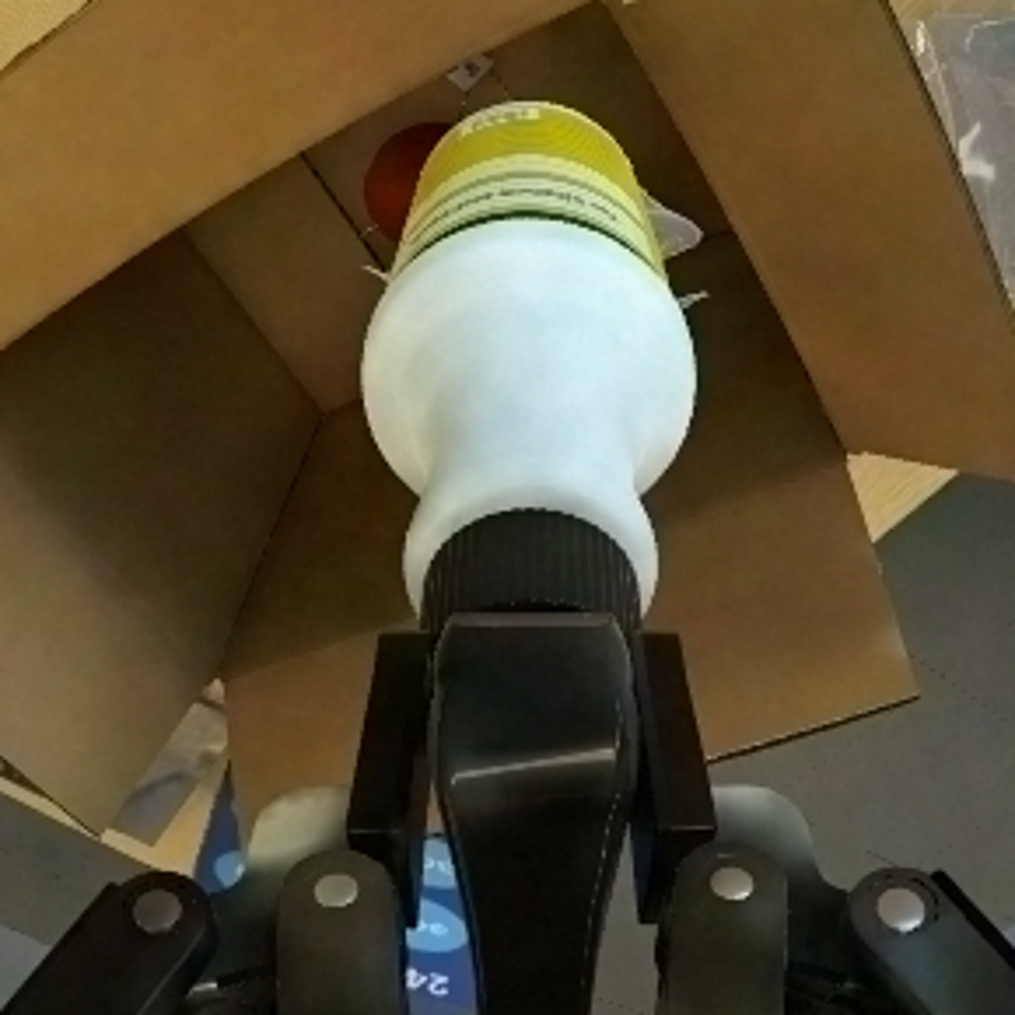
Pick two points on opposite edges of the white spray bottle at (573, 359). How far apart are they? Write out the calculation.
Real size ≈ 6.4 cm
Edges: (364, 356), (692, 362)
Apparent size = √((692 − 364)² + (362 − 356)²) = 328 px
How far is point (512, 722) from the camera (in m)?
0.104
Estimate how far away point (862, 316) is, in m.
0.339
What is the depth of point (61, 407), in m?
0.487
